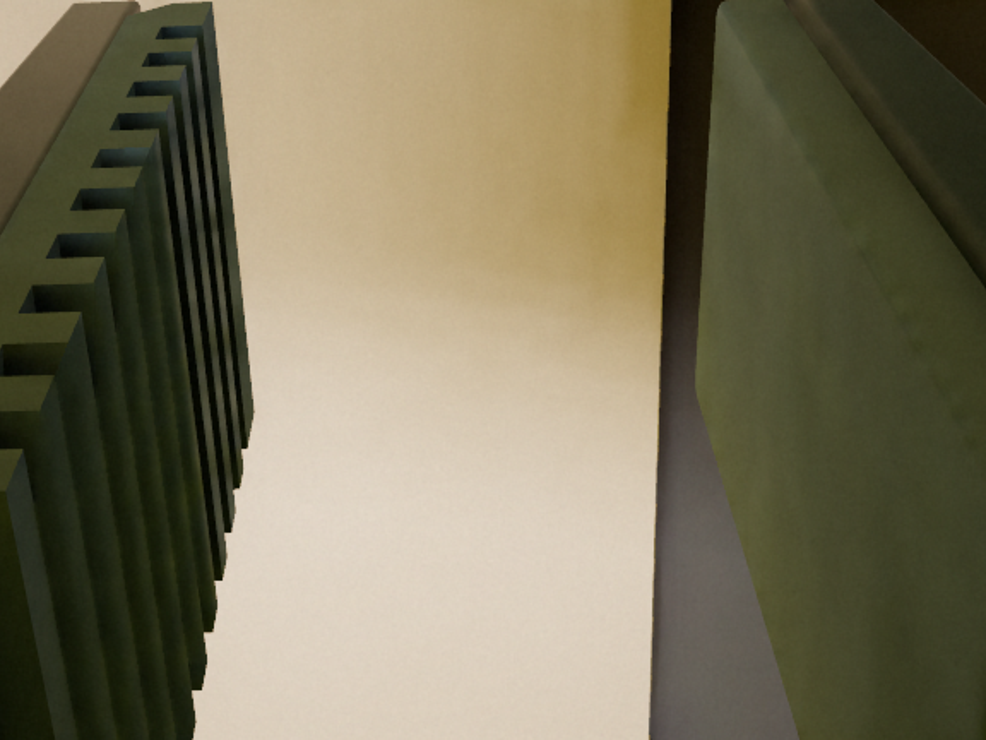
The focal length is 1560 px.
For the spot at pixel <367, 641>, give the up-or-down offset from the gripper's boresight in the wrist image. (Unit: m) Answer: A correction of 0.081 metres down.
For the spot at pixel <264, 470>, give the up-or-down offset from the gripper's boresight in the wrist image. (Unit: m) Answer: A correction of 0.060 metres down.
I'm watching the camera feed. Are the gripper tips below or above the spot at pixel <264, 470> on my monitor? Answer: The gripper tips appear above the spot at pixel <264, 470> in the photo.
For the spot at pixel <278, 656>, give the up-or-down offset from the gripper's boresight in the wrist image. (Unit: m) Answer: A correction of 0.087 metres down.
